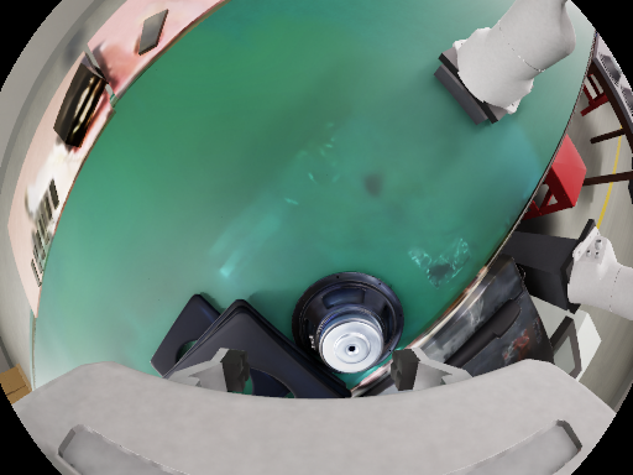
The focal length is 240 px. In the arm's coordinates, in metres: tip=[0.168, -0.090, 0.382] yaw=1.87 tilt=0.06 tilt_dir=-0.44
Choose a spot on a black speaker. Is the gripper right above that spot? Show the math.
Black speaker: pixel (371, 322)
Where the gripper would land: (324, 260)
Error right in the image ≈ 0.071 m
Error up in the image ≈ -0.077 m
Image right, in the arm's axes = (cos(yaw), sin(yaw)) = (cos(1.87), sin(1.87)) = (-0.295, 0.956)
Image up, in the arm's axes = (-sin(yaw), cos(yaw)) = (-0.956, -0.295)
Move = error right × image right + error up × image up = 0.071 × (-0.295, 0.956) + (-0.077) × (-0.956, -0.295) = (0.053, 0.091) m
New position = tip + move = (0.168, -0.090) + (0.053, 0.091) = (0.221, 0.001) m
Distance to move = √(0.053² + 0.091²) = 0.105 m
Lined up (within 0.02 m)? 0.105 ≥ 0.02, so no
